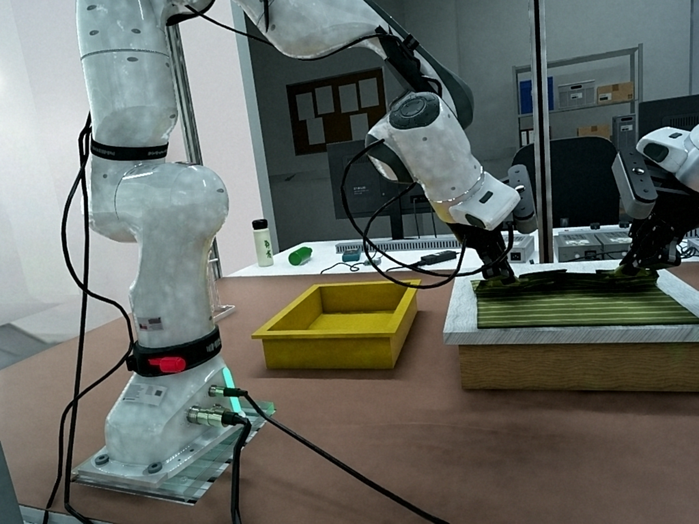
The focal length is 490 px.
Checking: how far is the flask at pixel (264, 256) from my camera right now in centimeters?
203.1 cm
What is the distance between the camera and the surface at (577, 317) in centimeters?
73.3 cm
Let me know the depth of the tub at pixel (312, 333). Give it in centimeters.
90.9 cm
